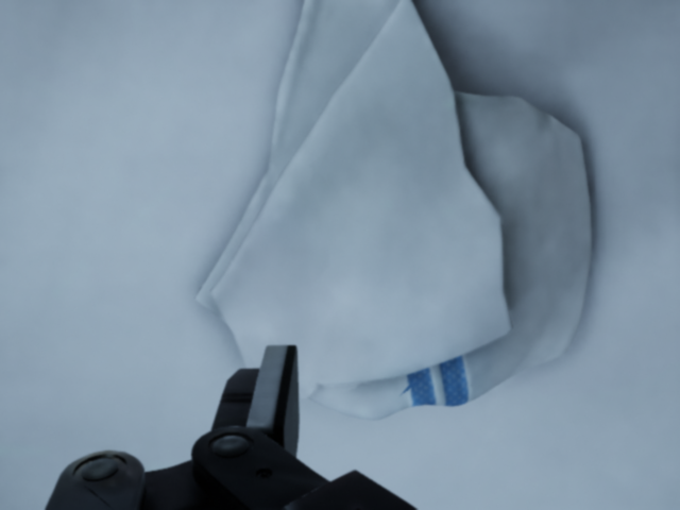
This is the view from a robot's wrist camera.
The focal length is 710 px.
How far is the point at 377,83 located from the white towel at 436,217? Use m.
Around 0.059 m.
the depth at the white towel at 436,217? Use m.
Around 0.259 m.
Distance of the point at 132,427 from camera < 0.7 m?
Yes.
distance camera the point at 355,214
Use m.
Around 0.277 m.
